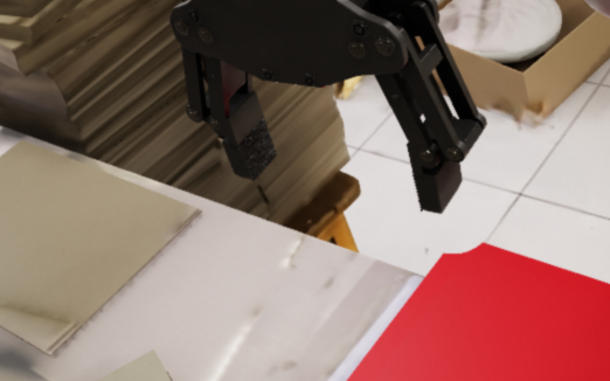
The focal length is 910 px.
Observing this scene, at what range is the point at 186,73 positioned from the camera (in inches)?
12.93

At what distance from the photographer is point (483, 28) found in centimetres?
211.4

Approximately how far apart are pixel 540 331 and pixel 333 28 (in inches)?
13.35

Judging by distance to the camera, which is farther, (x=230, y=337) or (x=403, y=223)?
(x=403, y=223)

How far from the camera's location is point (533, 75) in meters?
1.900

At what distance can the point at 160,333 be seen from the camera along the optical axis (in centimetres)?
62.6

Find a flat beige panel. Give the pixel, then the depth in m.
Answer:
(43, 246), 0.720 m

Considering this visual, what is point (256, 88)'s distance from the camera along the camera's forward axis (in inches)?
39.92

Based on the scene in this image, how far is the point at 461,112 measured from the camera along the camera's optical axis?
0.294m

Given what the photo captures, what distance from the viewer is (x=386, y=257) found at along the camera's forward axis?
5.812 ft

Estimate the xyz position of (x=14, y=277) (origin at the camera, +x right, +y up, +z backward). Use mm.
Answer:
(-220, -66, -699)

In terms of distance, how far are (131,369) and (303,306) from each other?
12.4 centimetres

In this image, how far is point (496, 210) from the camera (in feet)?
5.915

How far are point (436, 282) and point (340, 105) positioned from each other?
160.5 centimetres

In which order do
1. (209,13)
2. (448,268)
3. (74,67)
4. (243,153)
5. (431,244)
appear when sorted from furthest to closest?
1. (431,244)
2. (74,67)
3. (448,268)
4. (243,153)
5. (209,13)

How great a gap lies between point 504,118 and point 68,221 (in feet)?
4.717

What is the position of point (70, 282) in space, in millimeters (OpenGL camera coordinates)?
(-174, -68, -682)

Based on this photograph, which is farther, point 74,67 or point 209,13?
point 74,67
